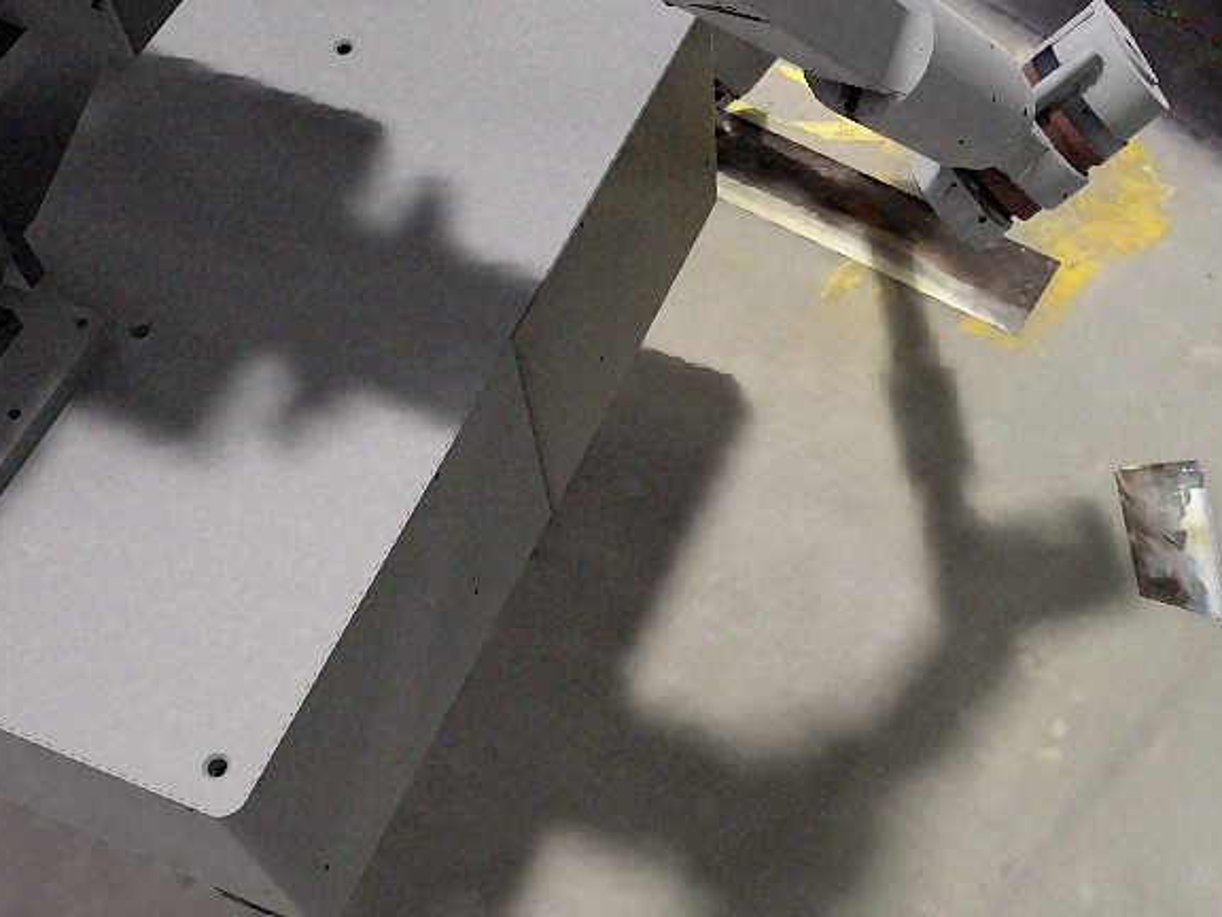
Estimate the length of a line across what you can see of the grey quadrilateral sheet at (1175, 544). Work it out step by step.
Real span ~ 6.9 cm
Opposite edges: (1130, 554), (1217, 536)
Apparent span = sqrt((1217 - 1130)**2 + (554 - 536)**2) = 89 px
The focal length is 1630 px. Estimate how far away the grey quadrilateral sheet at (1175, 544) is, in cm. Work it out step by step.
Depth = focal length * real span / apparent span = 1630 * 6.9 / 89 = 126.4 cm
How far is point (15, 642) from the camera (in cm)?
77.0
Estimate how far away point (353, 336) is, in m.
0.86
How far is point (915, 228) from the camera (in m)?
1.40
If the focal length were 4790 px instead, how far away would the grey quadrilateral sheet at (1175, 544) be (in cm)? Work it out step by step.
Depth = focal length * real span / apparent span = 4790 * 6.9 / 89 = 371.4 cm
